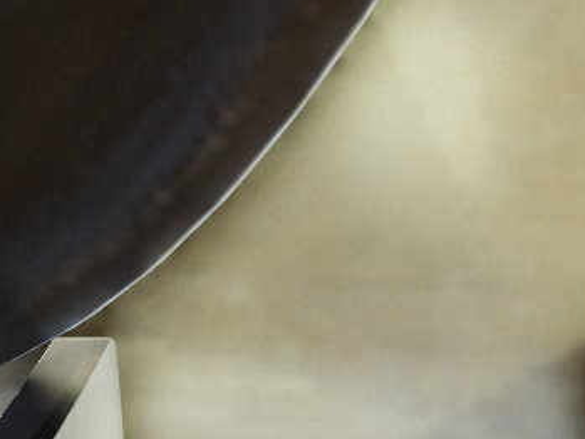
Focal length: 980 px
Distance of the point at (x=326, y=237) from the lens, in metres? The depth is 0.12 m.
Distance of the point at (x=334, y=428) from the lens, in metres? The depth is 0.13 m.
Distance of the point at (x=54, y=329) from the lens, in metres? The depth is 0.11 m.
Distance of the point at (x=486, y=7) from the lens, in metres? The depth is 0.11 m.
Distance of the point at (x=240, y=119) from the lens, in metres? The depth is 0.10 m.
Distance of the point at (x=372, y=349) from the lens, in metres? The depth is 0.12 m.
